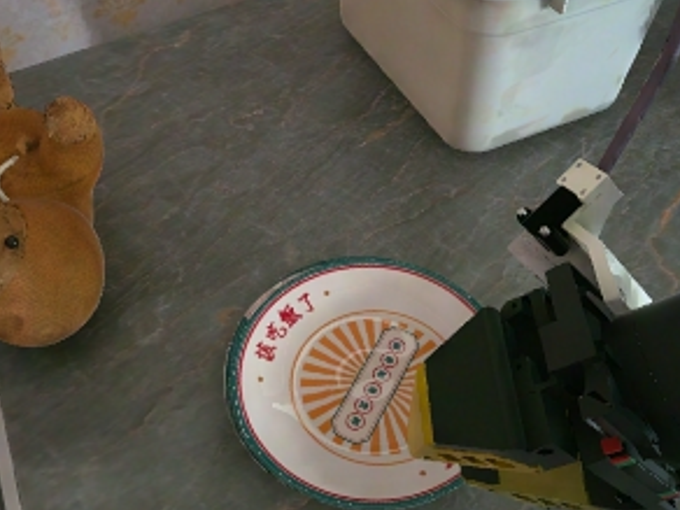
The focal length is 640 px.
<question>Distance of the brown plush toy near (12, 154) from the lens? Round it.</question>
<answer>It's roughly 50 cm from the lens.</answer>
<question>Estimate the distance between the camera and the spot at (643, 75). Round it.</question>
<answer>Roughly 67 cm from the viewpoint.</answer>
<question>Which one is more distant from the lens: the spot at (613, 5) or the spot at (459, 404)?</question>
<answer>Probably the spot at (613, 5).</answer>
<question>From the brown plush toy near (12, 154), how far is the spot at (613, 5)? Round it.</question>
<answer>49 cm or so.</answer>
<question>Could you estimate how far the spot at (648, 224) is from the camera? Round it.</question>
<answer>Approximately 54 cm.</answer>
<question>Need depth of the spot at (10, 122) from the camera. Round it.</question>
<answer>Maybe 51 cm.</answer>
